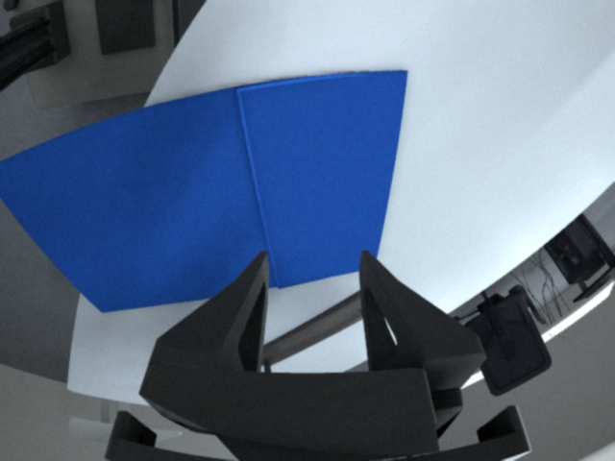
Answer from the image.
Camera distance of the swivel chair seen at column 509, row 342? Write numbers in words. -> One thousand five hundred sixty-one millimetres.
How far into the scene is the point at column 359, row 177, counting from the camera? Write numbers in words. -> Three hundred twenty-seven millimetres.
Tell me which of the blue towel seen at column 310, row 164 and the dark wooden towel rack seen at column 312, row 336 is more distant from the lens. -> The dark wooden towel rack.
I'd like the distance from the camera to the point at column 389, row 189. Write numbers in words. -> Three hundred fifty millimetres.
What's nearer the camera in this picture, the point at column 58, row 199 or the point at column 128, row 81? -> The point at column 58, row 199.
